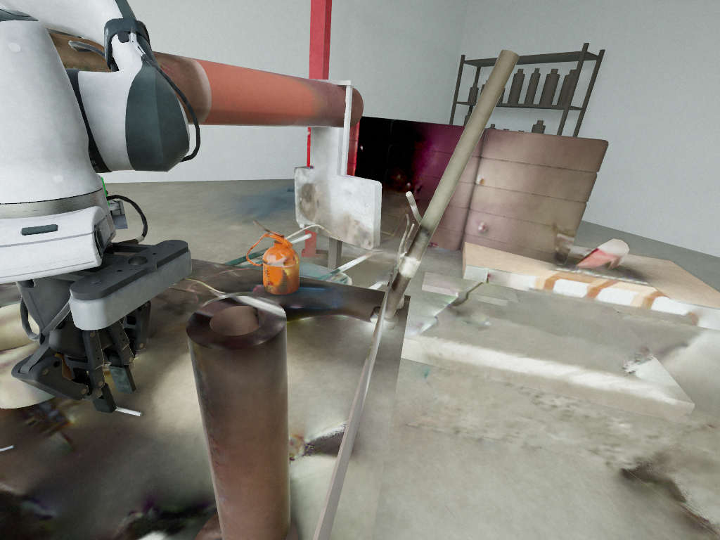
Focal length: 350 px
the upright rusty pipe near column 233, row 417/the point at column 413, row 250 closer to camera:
the upright rusty pipe near column 233, row 417
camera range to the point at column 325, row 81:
1.10 m
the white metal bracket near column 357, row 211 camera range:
1.17 m
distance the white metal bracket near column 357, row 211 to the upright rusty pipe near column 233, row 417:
1.02 m
